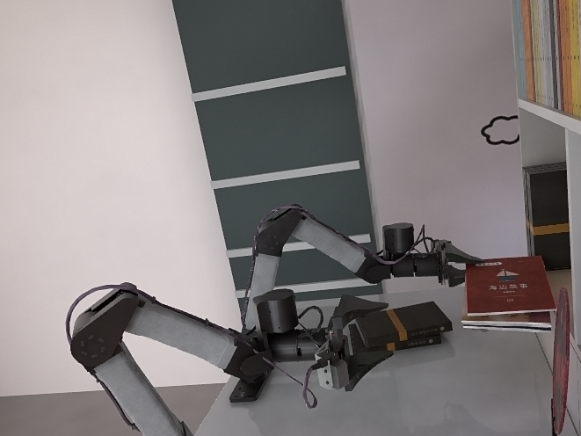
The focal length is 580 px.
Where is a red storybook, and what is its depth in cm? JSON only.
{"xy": [530, 279], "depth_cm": 121.1}
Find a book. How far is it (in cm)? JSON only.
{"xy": [414, 343], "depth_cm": 148.2}
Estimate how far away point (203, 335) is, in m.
0.945
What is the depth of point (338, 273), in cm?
273.7
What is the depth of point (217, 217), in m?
2.793
